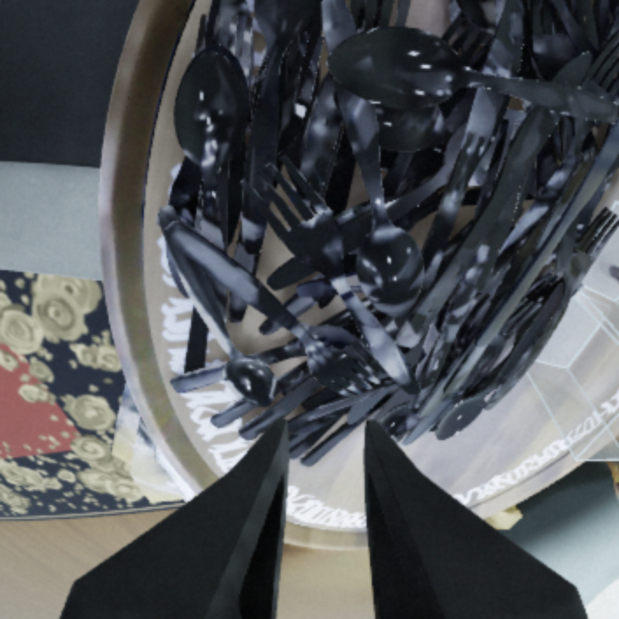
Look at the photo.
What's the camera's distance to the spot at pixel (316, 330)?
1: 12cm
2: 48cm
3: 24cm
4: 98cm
3

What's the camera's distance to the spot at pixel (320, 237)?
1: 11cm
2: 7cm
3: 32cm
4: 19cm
4

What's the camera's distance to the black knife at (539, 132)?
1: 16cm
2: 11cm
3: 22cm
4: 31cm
1

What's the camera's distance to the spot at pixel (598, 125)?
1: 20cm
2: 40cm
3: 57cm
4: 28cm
1

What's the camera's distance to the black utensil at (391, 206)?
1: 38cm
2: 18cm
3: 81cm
2

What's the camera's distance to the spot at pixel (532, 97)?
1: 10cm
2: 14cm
2

